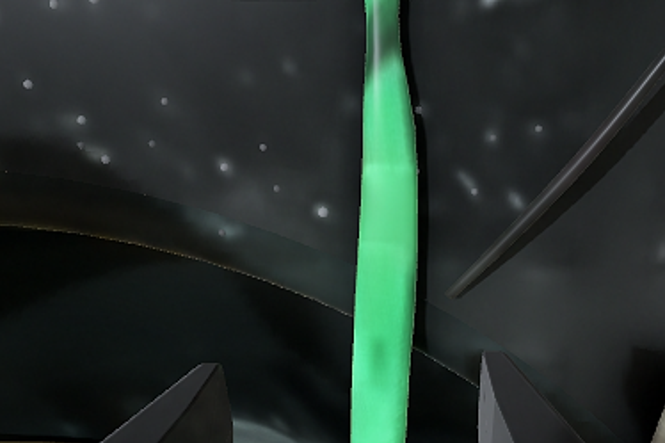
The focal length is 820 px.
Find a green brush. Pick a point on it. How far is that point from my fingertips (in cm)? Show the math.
Where the fingertips would meet: at (353, 392), depth ≈ 11.7 cm
Green brush: at (395, 157), depth ≈ 18.5 cm
Forward = object depth − fingertip depth = 18.5 − 11.7 = 6.8 cm
Right of the fingertips ≈ 0.5 cm
Down from the fingertips ≈ -4.7 cm
Total distance = √(forward² + right² + down²) = √(6.8² + 0.5² + (-4.7)²) = 8.3 cm
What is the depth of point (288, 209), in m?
0.198
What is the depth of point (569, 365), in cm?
21.0
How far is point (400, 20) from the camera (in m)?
0.184
